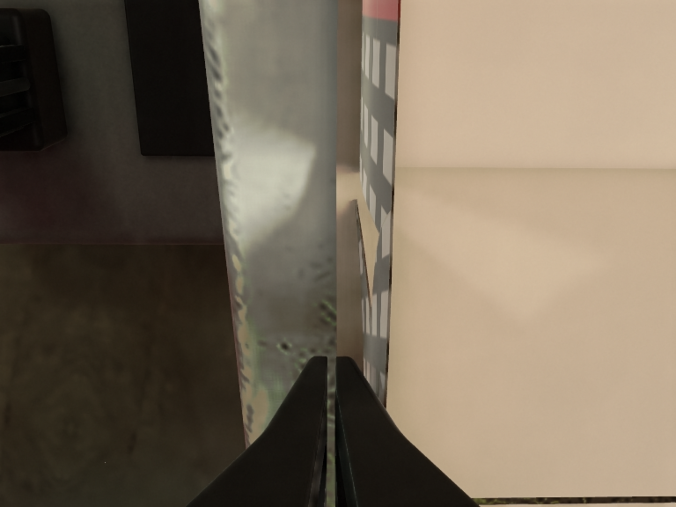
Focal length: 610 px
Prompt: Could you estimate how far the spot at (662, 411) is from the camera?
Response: 14.5 centimetres.

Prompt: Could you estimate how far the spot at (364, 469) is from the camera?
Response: 7.1 centimetres.

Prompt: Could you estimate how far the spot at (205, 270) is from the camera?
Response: 108.9 centimetres.

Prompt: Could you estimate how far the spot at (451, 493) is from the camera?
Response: 6.6 centimetres.

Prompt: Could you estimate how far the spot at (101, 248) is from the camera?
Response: 107.0 centimetres.

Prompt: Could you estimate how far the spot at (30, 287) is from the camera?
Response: 109.4 centimetres.

